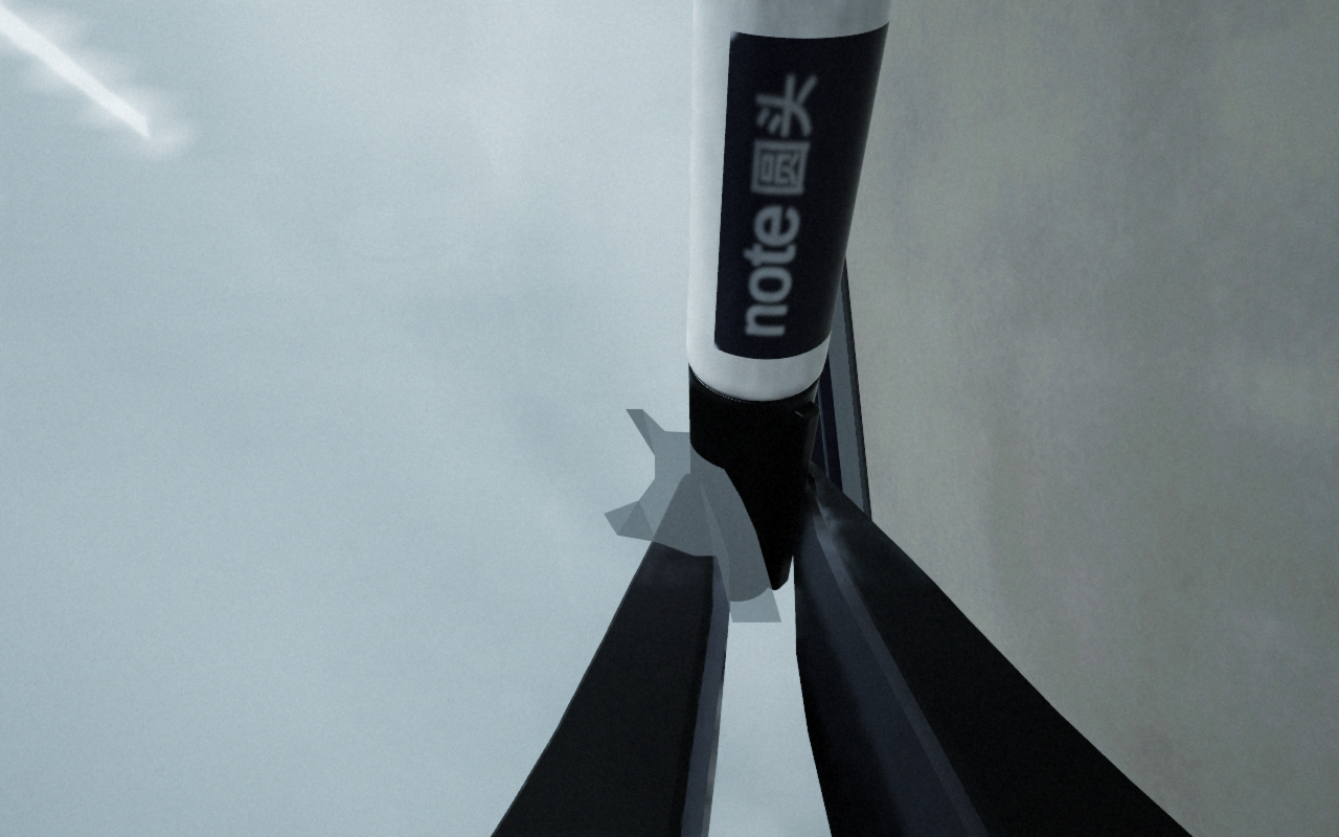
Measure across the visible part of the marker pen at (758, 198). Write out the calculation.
Real span ≈ 1.4 cm
Opposite edges: (689, 197), (855, 201)
Span in pixels = √((855 − 689)² + (201 − 197)²) = 166 px
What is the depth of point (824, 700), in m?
0.075
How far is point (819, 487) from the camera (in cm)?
8.4
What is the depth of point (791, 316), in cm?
6.7
